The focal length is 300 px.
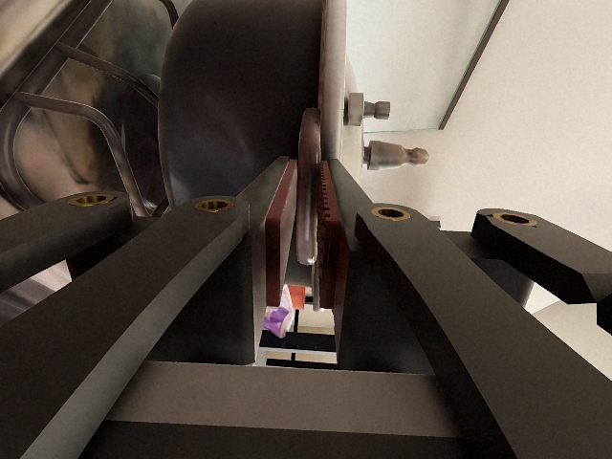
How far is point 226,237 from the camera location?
0.130 ft

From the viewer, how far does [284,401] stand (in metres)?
0.022

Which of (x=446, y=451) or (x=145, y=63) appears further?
(x=145, y=63)

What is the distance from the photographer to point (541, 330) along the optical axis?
0.023 m

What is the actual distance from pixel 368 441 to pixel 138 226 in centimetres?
4.7

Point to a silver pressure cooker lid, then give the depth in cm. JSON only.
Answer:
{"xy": [336, 96], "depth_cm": 12.7}

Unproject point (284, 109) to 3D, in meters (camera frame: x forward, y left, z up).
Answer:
(0.144, 0.010, 0.057)

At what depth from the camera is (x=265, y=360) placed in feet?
5.620

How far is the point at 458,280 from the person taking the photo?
30 millimetres

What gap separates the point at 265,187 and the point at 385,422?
0.063 metres

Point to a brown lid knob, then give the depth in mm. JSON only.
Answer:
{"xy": [382, 151], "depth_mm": 236}

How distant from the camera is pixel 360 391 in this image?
0.076 ft

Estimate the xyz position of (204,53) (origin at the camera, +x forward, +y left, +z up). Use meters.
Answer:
(0.151, 0.051, 0.089)

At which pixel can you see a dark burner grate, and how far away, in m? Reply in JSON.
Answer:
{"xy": [22, 98], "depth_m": 0.133}

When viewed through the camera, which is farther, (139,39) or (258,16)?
(139,39)

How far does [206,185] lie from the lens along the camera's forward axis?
0.523 feet

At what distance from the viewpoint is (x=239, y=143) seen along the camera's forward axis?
0.490 feet

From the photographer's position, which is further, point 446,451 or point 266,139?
point 266,139

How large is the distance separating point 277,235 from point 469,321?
41 millimetres

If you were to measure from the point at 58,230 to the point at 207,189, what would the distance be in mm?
127
